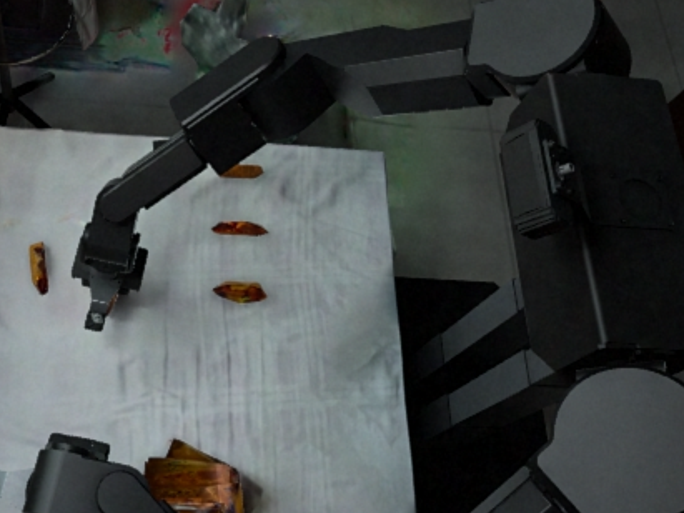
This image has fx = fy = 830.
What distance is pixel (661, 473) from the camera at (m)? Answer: 0.67
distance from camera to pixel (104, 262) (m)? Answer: 1.12
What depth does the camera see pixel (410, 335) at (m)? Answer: 1.71
